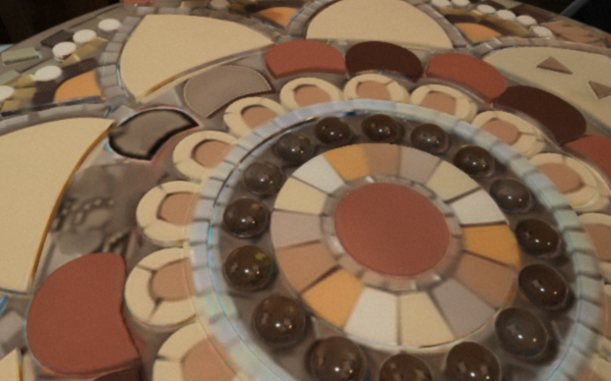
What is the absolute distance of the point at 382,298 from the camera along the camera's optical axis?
0.172 meters

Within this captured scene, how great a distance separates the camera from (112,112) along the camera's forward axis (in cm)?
23.7

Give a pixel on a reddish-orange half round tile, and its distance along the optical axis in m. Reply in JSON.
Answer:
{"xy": [80, 293], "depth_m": 0.167}

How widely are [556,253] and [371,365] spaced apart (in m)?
0.095

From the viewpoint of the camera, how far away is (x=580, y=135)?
0.785 feet

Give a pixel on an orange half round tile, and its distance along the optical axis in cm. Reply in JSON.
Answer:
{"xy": [287, 58], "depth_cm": 27.0}

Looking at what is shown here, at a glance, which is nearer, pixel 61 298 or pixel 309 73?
pixel 61 298

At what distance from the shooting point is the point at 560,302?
0.175m

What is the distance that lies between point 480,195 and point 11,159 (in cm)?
21.3

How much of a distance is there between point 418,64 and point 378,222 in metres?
0.125

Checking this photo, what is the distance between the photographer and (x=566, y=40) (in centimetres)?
30.7

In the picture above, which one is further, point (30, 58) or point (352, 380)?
point (30, 58)

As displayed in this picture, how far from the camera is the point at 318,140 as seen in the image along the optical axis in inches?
9.06

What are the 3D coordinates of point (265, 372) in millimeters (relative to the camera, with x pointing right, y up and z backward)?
(-13, -60, -152)

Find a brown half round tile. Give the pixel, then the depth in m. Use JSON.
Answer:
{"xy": [384, 59], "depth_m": 0.275}

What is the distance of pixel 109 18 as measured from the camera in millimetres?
296

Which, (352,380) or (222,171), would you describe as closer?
(352,380)

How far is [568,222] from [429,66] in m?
0.121

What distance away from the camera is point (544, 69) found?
277 millimetres

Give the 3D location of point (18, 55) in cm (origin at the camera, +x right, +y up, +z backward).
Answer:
(-16.3, 7.7, -26.0)
